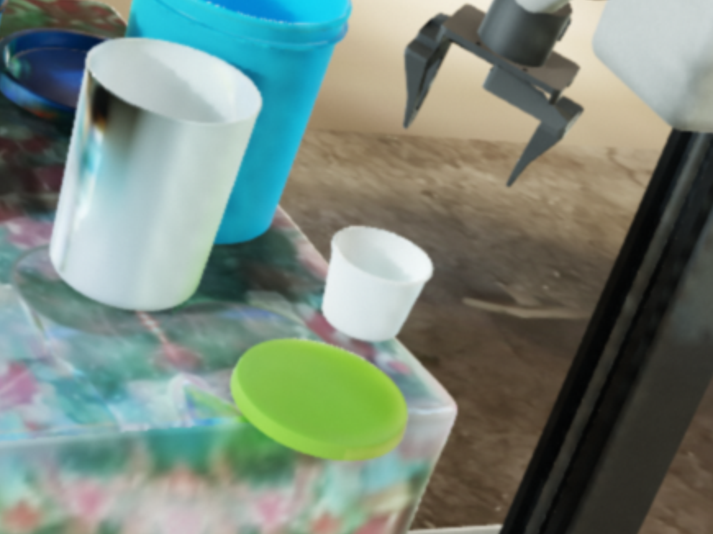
The actual distance between the white plastic cup near [369, 256] and the white tub near [130, 190] is close to 0.25 m.
As the crow flies, the spot at [282, 30] to the lime green lid near [333, 390] is 0.29 m.
The spot at [186, 156] is at a depth of 1.31 m.
The distance from the camera to the white plastic cup near [369, 256] is 1.49 m.
From the viewpoint of this photo, the white tub near [130, 190] is 1.32 m away.
From the viewpoint of this photo, the spot at [281, 36] is 1.42 m away.
The picture puts the lime green lid near [333, 390] at a depth of 1.35 m.
The camera depth at the spot at [92, 192] is 1.34 m.
